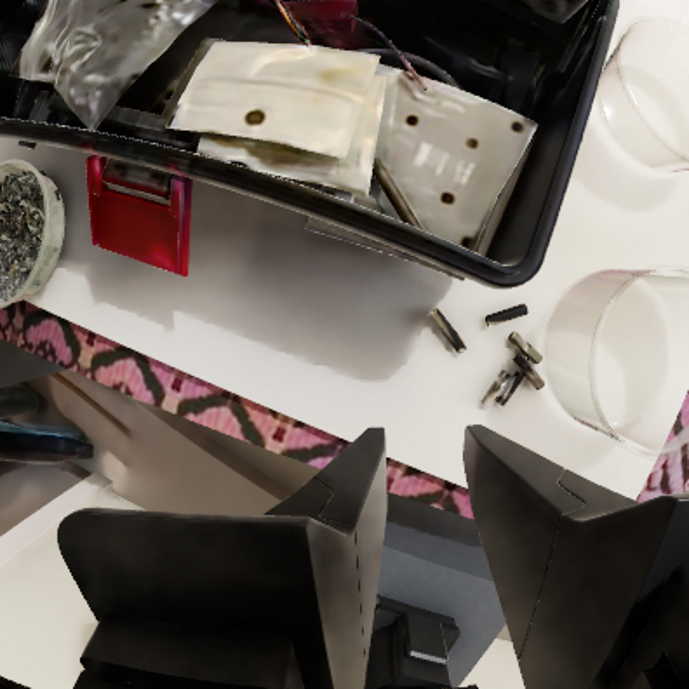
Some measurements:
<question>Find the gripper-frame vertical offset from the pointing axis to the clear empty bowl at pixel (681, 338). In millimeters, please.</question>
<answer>3 mm up</answer>
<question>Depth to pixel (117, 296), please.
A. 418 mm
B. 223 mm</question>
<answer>B</answer>
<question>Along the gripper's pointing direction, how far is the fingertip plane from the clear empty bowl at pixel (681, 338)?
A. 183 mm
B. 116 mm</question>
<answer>B</answer>
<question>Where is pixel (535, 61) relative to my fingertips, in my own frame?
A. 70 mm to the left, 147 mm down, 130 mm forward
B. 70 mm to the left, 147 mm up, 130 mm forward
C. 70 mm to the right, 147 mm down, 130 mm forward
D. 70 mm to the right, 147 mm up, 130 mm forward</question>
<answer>D</answer>
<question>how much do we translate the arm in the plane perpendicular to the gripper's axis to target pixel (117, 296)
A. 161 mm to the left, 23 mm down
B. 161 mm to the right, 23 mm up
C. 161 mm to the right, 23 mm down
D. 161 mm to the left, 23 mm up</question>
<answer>D</answer>
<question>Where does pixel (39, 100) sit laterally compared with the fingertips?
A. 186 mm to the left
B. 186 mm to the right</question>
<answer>A</answer>
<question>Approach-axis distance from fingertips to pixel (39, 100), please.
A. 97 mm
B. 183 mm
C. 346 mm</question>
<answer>A</answer>
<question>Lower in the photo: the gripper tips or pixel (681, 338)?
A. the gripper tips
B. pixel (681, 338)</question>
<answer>A</answer>
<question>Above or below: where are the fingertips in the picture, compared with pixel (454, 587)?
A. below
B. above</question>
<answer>B</answer>
